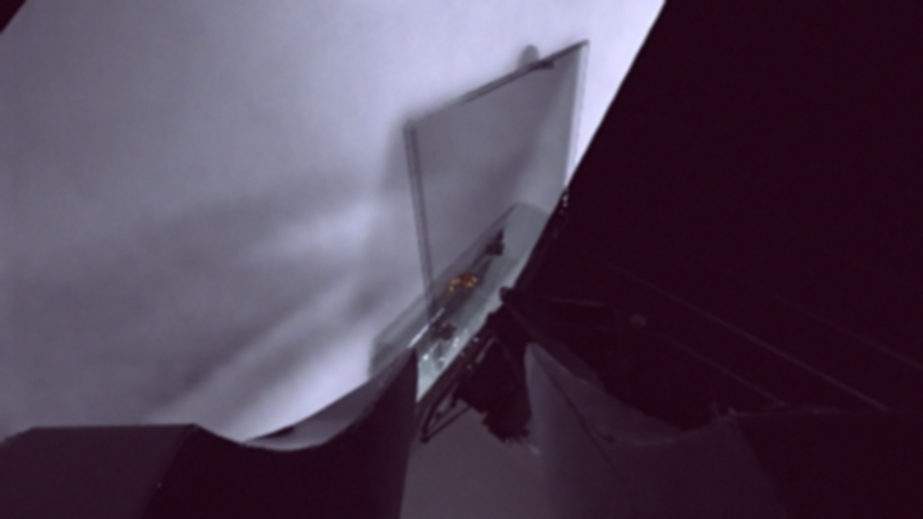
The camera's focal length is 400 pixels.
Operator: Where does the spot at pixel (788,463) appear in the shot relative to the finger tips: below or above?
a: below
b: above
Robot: a
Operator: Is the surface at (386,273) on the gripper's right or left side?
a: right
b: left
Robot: b
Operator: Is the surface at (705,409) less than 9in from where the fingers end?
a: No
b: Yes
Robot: b
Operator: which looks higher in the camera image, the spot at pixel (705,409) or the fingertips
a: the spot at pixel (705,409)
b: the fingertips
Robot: b
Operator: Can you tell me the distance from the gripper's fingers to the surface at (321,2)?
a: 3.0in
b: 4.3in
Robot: b
